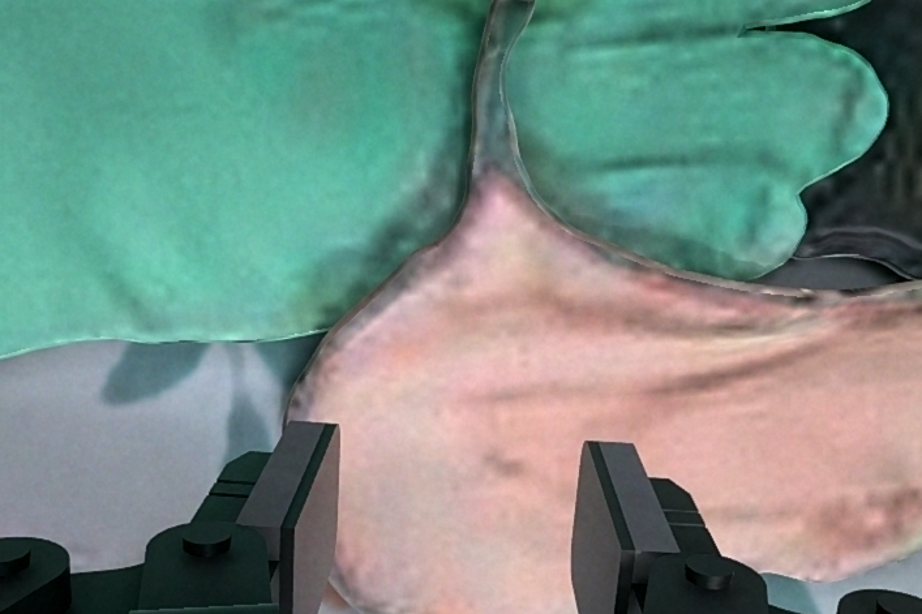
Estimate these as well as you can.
* **the surface at x=4, y=488 lateral side vs the fingertips:** left
* **the surface at x=65, y=499 left/right from fingers (meters; count right as positive):** -0.09
* **the surface at x=4, y=488 along-axis offset from the gripper tips (meters):** 0.09
* **fingertip-to-surface at x=467, y=433 distance (meters):** 0.09
* **depth to the surface at x=65, y=499 (meters):** 0.25
